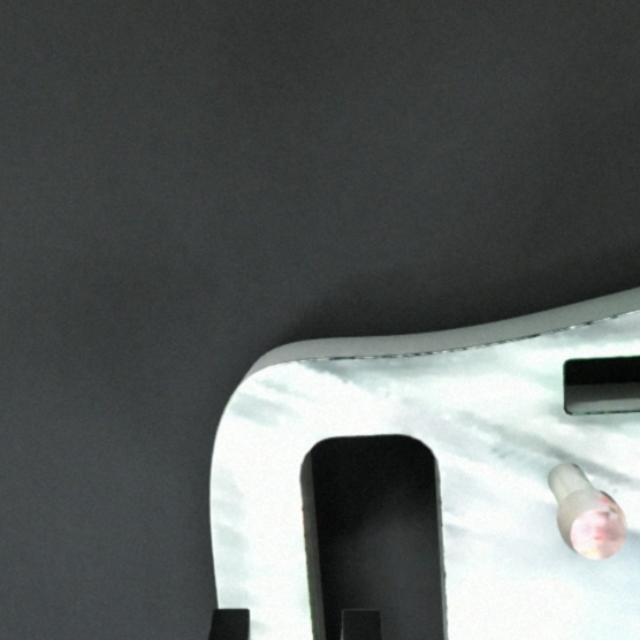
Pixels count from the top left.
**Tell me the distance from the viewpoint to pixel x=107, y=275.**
Looking through the camera, pixel x=107, y=275 is about 7.2 inches away.

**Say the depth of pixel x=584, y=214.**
The estimated depth of pixel x=584, y=214 from the camera is 6.8 inches.

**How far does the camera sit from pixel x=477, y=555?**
Seen from the camera, pixel x=477, y=555 lies at a depth of 6.5 inches.

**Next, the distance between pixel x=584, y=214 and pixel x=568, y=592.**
The real-world distance between pixel x=584, y=214 and pixel x=568, y=592 is approximately 3.1 inches.

